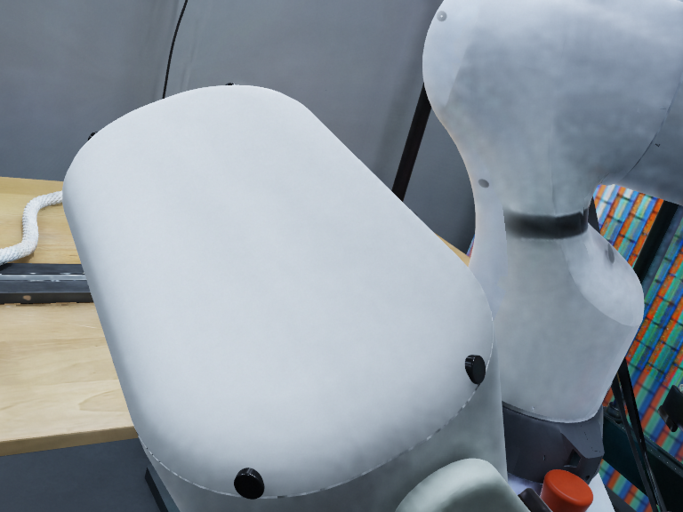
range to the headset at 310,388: 15.5 cm.
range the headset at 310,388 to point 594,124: 27.2 cm.
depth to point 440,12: 39.5 cm.
